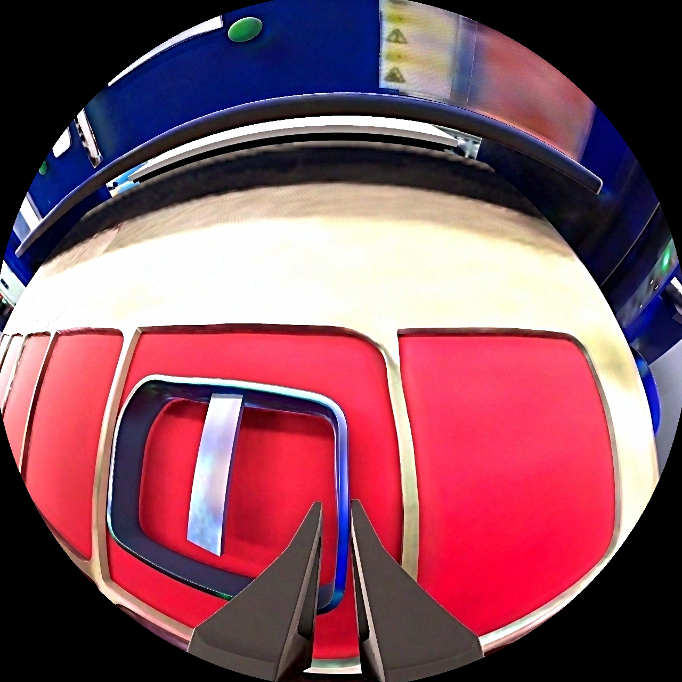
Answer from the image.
Q1. How close are the fingertips to the beige slab at [306, 269], distance-wise?
A1. Looks like 15.8 cm.

